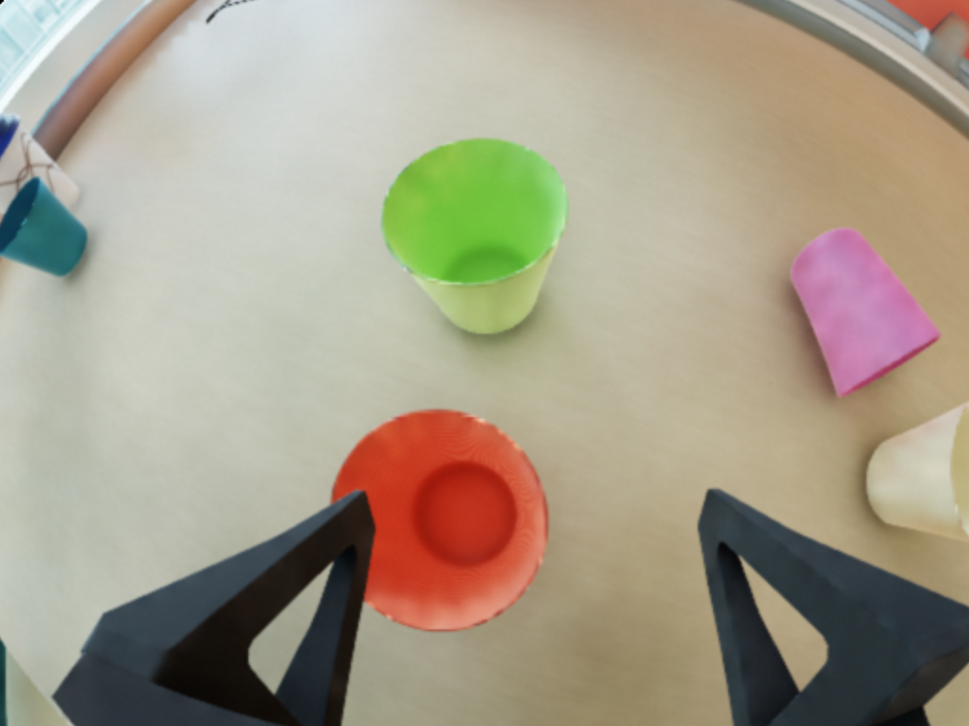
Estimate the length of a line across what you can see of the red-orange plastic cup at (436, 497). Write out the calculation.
Physical span ≈ 7.8 cm
Edge pixels: (407, 413), (481, 623)
Span in the image = √((481 − 407)² + (623 − 413)²) = 223 px
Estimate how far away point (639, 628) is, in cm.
22.3
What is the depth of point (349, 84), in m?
0.29
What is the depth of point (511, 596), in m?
0.15
